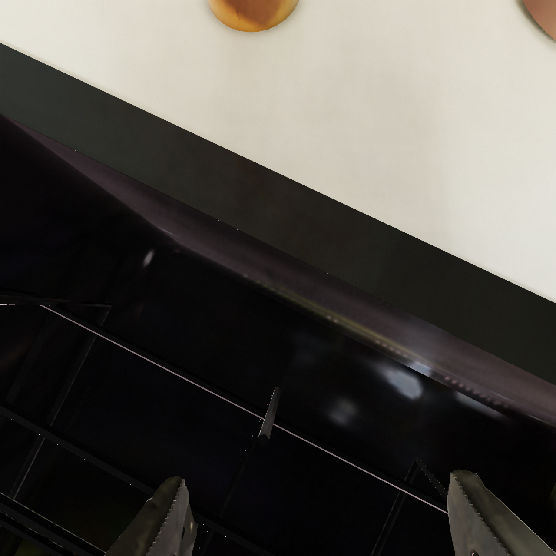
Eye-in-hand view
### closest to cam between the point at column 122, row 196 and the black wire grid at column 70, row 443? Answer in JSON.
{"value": "black wire grid at column 70, row 443"}

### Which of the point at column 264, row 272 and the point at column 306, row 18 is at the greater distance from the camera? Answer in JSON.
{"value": "point at column 264, row 272"}

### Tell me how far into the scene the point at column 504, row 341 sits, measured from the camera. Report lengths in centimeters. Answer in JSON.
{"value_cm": 11.2}

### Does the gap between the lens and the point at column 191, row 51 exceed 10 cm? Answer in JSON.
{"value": true}

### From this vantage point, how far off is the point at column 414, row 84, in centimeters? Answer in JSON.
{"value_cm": 12.2}

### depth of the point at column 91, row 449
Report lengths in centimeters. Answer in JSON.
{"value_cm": 12.0}

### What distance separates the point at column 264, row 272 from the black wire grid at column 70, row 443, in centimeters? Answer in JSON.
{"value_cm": 11.5}

